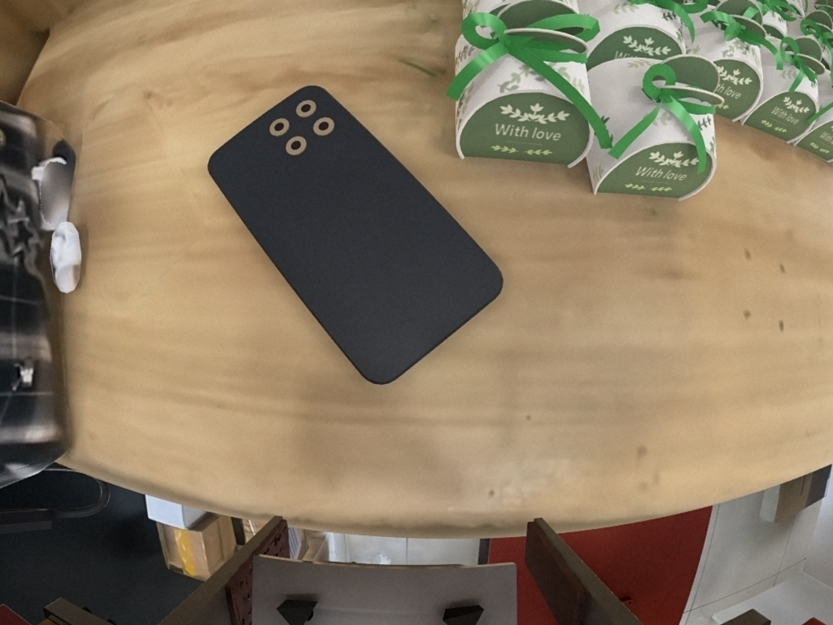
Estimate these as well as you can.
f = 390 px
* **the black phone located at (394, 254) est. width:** 0.087 meters
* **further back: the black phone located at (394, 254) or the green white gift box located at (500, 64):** the black phone
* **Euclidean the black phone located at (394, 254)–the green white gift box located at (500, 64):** 0.106 meters
